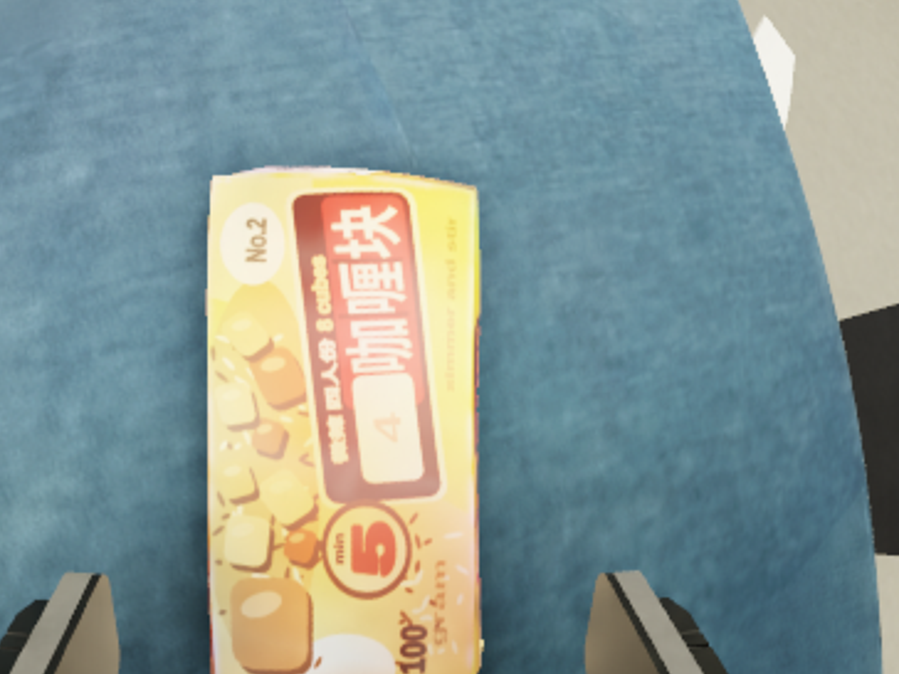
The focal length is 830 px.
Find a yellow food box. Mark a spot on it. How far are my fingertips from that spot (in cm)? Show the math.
Where the fingertips would meet: pixel (353, 604), depth ~ 14.5 cm
Yellow food box: pixel (332, 383), depth ~ 23.3 cm
Ahead = object depth - fingertip depth = 23.3 - 14.5 = 8.8 cm
Right of the fingertips ~ -0.4 cm
Down from the fingertips ~ -3.9 cm
Distance = sqrt(ahead**2 + right**2 + down**2) = sqrt(8.8**2 + (-0.4)**2 + (-3.9)**2) = 9.6 cm
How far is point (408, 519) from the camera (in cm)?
23.0
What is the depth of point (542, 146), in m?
0.269
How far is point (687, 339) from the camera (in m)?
0.267
